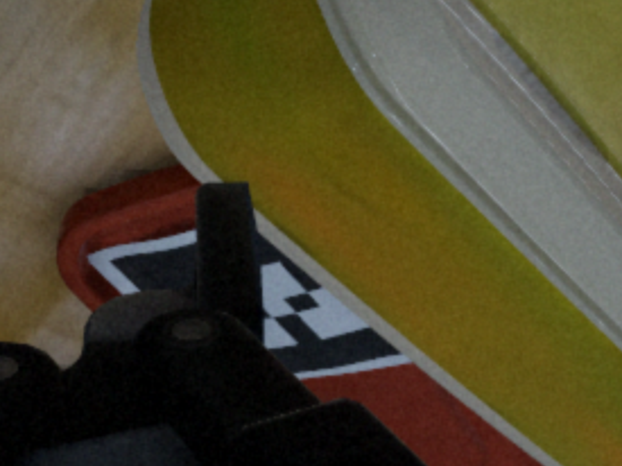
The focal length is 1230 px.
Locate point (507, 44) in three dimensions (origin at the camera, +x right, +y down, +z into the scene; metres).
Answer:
(0.052, -0.050, 0.328)

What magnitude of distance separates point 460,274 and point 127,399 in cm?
12.2

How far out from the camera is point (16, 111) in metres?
0.369

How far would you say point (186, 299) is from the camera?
13.7 centimetres

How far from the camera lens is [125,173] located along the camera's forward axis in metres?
0.385

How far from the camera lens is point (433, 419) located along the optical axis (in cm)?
47.5

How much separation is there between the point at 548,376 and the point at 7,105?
190 mm

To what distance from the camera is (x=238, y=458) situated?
10.0 centimetres

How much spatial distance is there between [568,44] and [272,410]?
237 millimetres

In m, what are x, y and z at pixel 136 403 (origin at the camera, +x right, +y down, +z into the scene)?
(-0.017, 0.017, 0.119)

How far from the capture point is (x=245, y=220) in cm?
15.0

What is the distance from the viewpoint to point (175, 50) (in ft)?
0.710

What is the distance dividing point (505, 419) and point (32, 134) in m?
0.177

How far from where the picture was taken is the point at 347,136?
20.6 centimetres

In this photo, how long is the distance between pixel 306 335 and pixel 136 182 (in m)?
0.093

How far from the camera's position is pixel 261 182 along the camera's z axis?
0.223 m

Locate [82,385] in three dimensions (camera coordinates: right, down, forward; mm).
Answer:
(-23, 15, 122)
